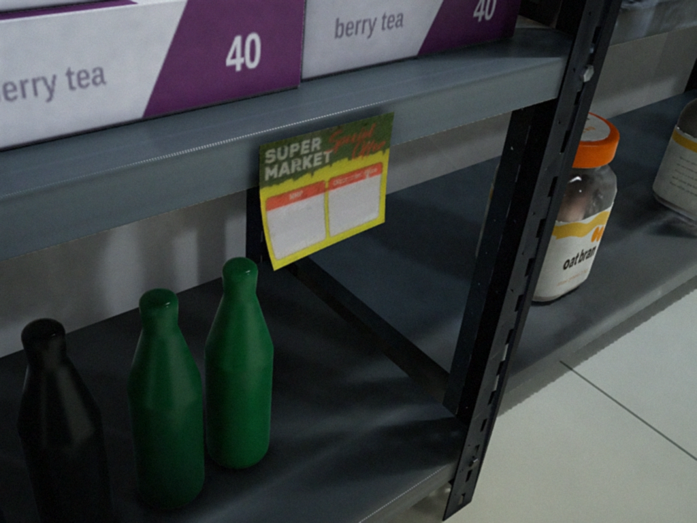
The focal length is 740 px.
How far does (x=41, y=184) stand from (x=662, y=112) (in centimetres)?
148.5

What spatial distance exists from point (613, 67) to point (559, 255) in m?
0.70

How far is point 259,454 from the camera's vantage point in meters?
0.69

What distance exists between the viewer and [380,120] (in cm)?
39.8

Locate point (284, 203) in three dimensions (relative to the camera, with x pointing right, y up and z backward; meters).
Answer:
(-0.033, 0.030, -0.381)

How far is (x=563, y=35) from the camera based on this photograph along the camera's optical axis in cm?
52.9

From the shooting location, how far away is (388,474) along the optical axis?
0.71 metres

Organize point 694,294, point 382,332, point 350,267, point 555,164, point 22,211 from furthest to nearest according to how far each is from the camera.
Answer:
1. point 694,294
2. point 350,267
3. point 382,332
4. point 555,164
5. point 22,211

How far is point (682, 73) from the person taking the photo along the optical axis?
1.65 m

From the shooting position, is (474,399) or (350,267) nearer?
(474,399)

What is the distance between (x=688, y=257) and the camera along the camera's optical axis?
1.08 m

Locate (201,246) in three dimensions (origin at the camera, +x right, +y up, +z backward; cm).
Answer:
(-19.7, 2.0, -98.9)

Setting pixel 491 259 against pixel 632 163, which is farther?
pixel 632 163

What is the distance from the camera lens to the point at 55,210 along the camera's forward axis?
0.31 metres

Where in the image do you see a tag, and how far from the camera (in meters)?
(310, 171), 0.383 meters

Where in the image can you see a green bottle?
(237,346)

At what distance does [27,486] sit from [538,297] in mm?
619

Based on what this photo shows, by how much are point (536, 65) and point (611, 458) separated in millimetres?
572

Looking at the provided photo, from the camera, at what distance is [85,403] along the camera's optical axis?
1.791 ft
